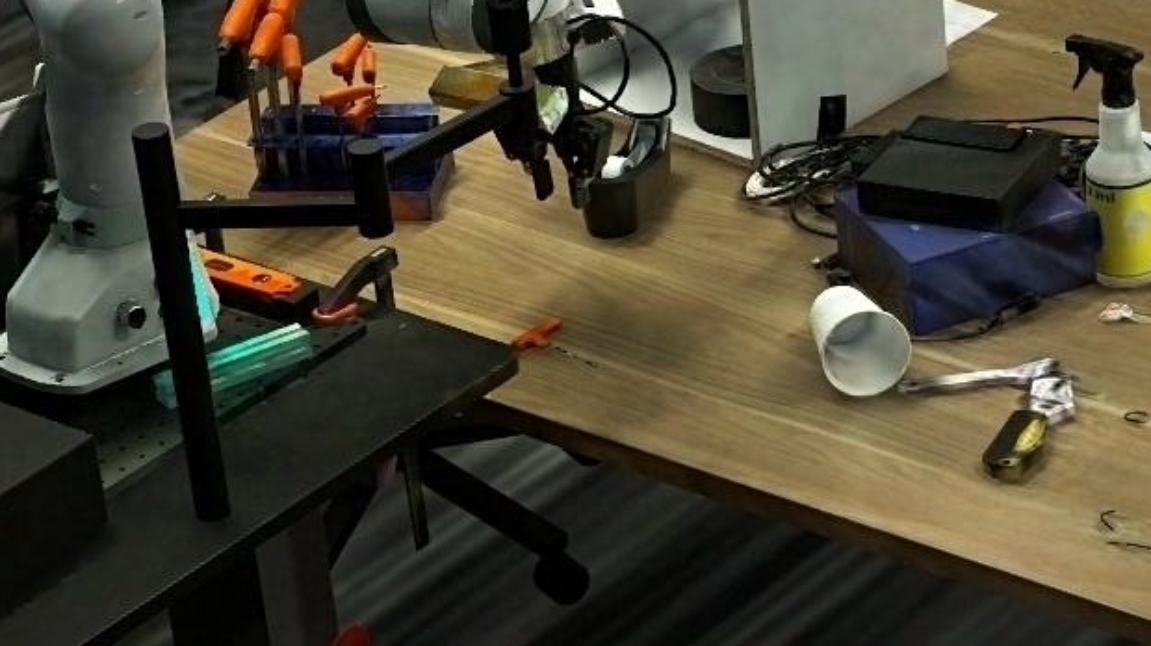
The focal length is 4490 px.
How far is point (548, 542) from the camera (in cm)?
525.1
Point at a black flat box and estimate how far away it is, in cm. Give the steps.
Location: (953, 164)
Opposite edges: (852, 165), (1050, 181)
Size in pixels = sqrt((1050 - 852)**2 + (181 - 165)**2) = 199 px
True size ~ 19.5 cm
Distance = focal length * true size / size in pixels = 4490 * 19.5 / 199 = 440.0 cm
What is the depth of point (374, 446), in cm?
401.8
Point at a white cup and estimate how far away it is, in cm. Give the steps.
Location: (866, 342)
Opposite edges: (818, 350), (904, 328)
Size in pixels = sqrt((904 - 818)**2 + (350 - 328)**2) = 89 px
True size ~ 8.5 cm
Distance = focal length * true size / size in pixels = 4490 * 8.5 / 89 = 428.8 cm
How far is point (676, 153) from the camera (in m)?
4.702
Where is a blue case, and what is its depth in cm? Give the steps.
Location: (921, 288)
Opposite edges: (839, 265), (1094, 250)
Size in pixels = sqrt((1094 - 839)**2 + (265 - 250)**2) = 255 px
True size ~ 25.6 cm
Distance = focal length * true size / size in pixels = 4490 * 25.6 / 255 = 450.8 cm
